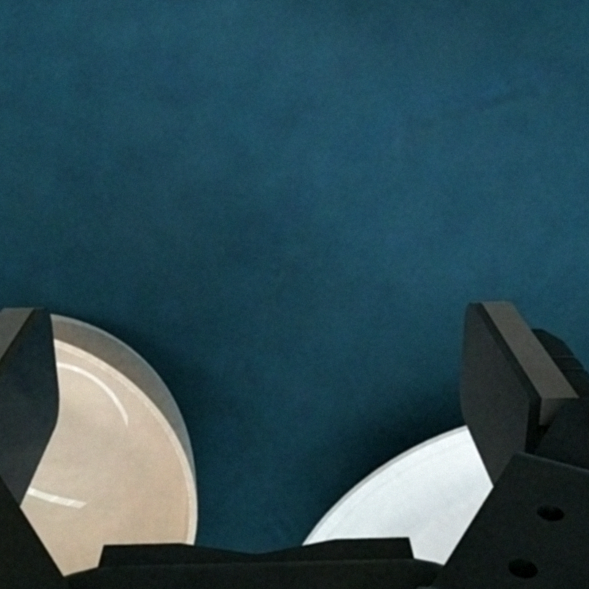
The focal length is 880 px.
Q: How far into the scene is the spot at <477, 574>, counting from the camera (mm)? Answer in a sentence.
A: Seen from the camera, the spot at <477, 574> lies at a depth of 75 mm.
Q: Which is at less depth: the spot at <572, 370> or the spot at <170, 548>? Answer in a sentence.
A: In this photo, of the spot at <572, 370> and the spot at <170, 548>, the one closer to the camera is the spot at <170, 548>.
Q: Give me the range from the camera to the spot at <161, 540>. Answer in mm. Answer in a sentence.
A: The spot at <161, 540> is at a depth of 306 mm.
